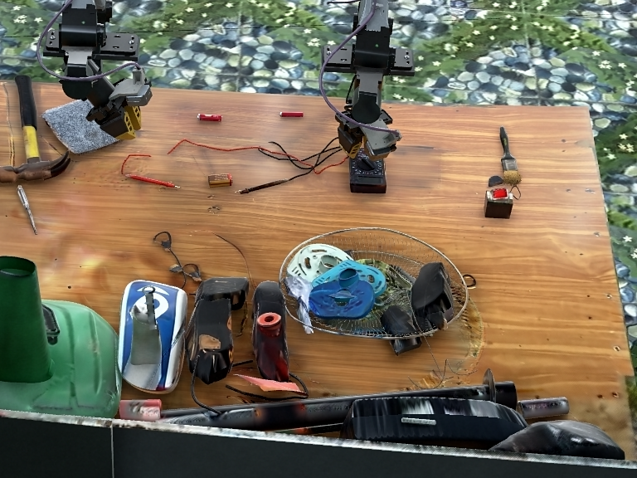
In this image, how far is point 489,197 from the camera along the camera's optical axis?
3371mm

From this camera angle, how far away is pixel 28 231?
3.253 m

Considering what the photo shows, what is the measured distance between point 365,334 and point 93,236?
0.596m

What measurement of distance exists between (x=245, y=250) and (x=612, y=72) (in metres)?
2.087

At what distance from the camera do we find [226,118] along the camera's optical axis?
11.741ft

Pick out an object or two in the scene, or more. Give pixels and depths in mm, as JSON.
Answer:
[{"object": "light blue slotted cover", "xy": [347, 275], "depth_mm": 3115}, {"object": "blue plastic plate", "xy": [323, 308], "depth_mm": 3065}, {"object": "round wire mesh", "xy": [298, 284], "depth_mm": 3135}, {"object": "yellow handled hammer", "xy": [33, 161], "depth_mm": 3374}]

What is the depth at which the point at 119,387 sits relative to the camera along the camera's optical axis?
2.930m

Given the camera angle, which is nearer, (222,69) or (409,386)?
(409,386)

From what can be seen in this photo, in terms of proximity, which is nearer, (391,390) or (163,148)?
(391,390)

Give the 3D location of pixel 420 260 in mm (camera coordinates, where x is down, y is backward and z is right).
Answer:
(42, -3281, 201)

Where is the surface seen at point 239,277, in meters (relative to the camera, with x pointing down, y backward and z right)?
(0.073, -3.155, -0.151)

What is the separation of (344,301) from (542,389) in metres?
0.398

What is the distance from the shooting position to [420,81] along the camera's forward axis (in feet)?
16.061

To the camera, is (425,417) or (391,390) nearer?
(425,417)

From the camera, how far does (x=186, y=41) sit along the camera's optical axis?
4.964 meters

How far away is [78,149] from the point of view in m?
3.438

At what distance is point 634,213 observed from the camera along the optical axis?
177.51 inches

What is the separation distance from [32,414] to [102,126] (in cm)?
82.7
